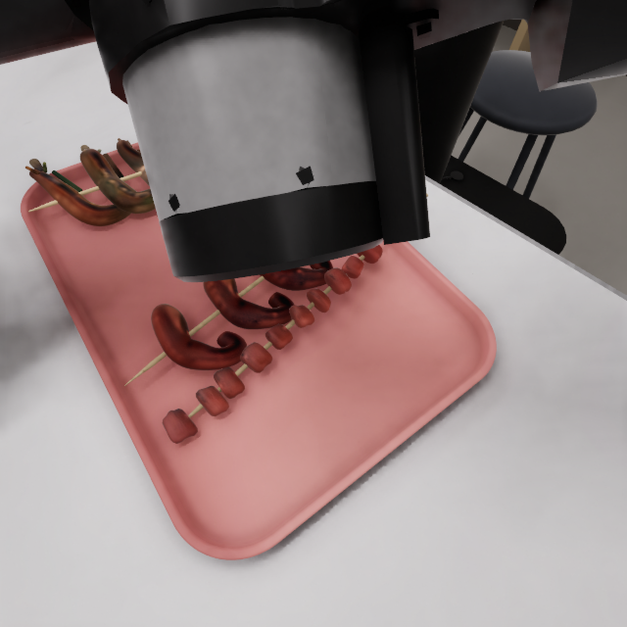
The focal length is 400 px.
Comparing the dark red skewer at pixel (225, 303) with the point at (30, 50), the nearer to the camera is the point at (30, 50).
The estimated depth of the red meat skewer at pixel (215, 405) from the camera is 217 millimetres.
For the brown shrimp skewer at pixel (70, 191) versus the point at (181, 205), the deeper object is the brown shrimp skewer at pixel (70, 191).
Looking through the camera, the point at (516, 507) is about 209 millimetres away.
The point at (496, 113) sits 873 millimetres from the camera.
